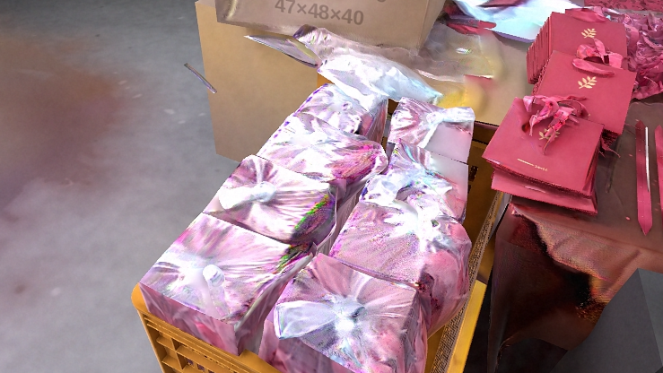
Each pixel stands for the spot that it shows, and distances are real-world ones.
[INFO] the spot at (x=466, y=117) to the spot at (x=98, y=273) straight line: 0.95 metres
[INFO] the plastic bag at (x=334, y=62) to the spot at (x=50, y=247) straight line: 0.88 metres
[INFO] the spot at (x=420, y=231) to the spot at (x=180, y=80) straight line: 1.50 metres
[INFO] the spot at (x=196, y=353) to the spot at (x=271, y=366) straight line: 0.16 metres
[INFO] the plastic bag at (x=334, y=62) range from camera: 0.99 metres
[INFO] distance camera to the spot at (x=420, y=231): 0.63 metres
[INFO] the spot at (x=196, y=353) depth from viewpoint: 0.69 metres
